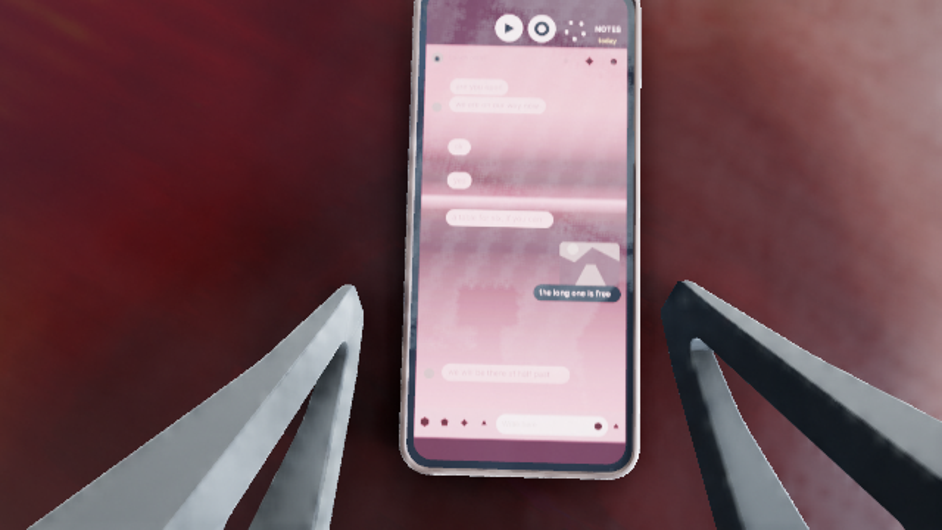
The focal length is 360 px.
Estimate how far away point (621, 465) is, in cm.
11.3
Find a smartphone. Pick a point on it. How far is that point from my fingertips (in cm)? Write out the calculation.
Where the fingertips would meet: pixel (512, 298), depth ≈ 10.2 cm
Smartphone: pixel (562, 273), depth ≈ 11.5 cm
Ahead = object depth − fingertip depth = 11.5 − 10.2 = 1.3 cm
Right of the fingertips ≈ 1.8 cm
Down from the fingertips ≈ -0.7 cm
Straight-line distance = √(ahead² + right² + down²) = √(1.3² + 1.8² + (-0.7)²) = 2.3 cm
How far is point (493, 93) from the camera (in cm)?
11.8
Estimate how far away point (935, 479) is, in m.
0.04
